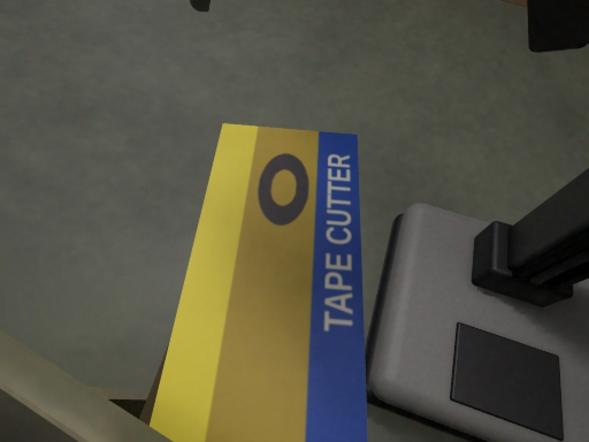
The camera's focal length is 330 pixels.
> the spot at (397,373) or the spot at (298,170) nearer to camera
The spot at (298,170)
> Please give distance of the spot at (272,345) from the spot at (229,269).
4.0cm
> The spot at (484,420): more than 26cm from the lens or not? Yes or no?
Yes
> please estimate depth for the spot at (272,345)
14.1cm
> Which has the larger distance to the camera, the spot at (343,402) or the spot at (229,269)?
The spot at (229,269)
> Estimate the camera's range to the spot at (350,322).
14.7cm
> Between the spot at (397,373) and the spot at (350,322), how far is it?
56.3cm
